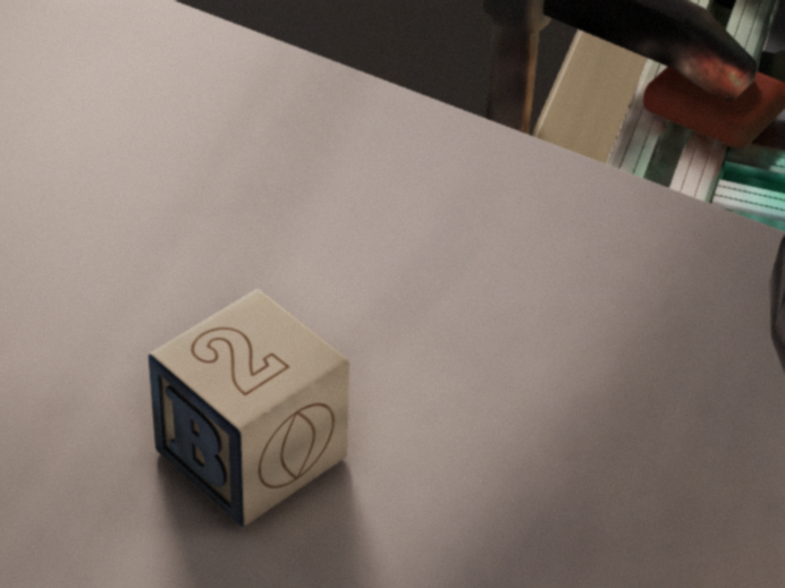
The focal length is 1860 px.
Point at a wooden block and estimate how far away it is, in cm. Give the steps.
Pixel: (219, 380)
Opposite edges: (197, 324), (306, 483)
Size in the image = sqrt((306 - 197)**2 + (483 - 324)**2) = 193 px
Real size ~ 4.1 cm
Depth = focal length * real size / size in the image = 1860 * 4.1 / 193 = 39.5 cm
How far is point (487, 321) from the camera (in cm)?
43.8
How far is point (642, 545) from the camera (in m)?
0.39
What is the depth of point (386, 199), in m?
0.47
